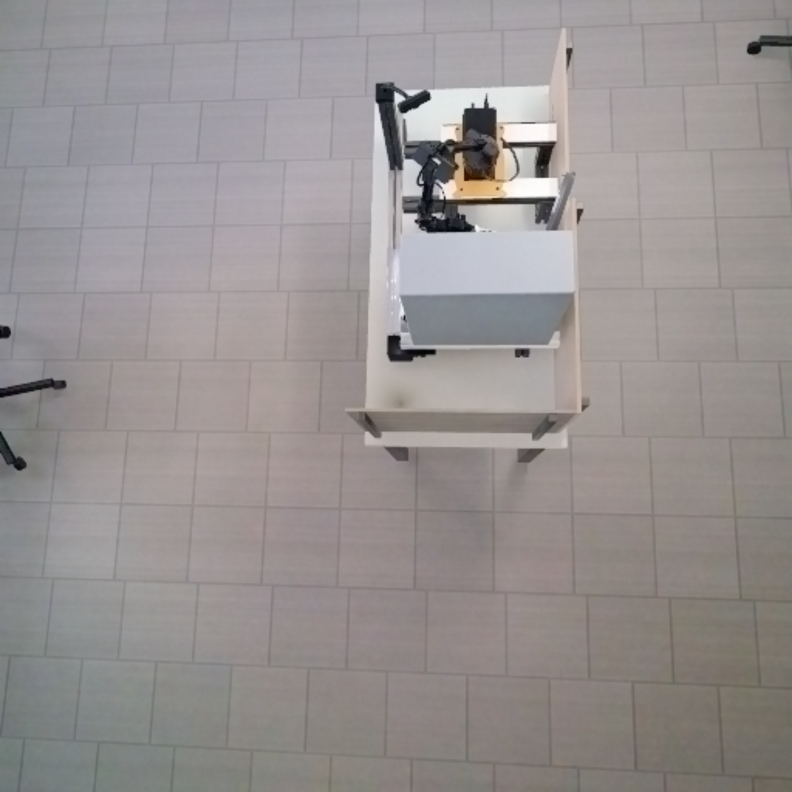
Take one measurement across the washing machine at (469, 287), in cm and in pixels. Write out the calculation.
Physical size ≈ 37.5 cm
Opposite edges: (399, 287), (575, 287)
Apparent size = 575 − 399 = 176 px
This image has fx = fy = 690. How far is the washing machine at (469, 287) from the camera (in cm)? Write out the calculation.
Distance = focal length × physical size / apparent size = 690 × 37.5 / 176 = 147.0 cm
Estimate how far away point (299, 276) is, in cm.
295.9
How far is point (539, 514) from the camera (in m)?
2.690
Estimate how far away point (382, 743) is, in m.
2.586
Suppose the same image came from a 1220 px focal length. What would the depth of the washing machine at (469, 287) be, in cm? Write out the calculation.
Distance = focal length × physical size / apparent size = 1220 × 37.5 / 176 = 259.9 cm
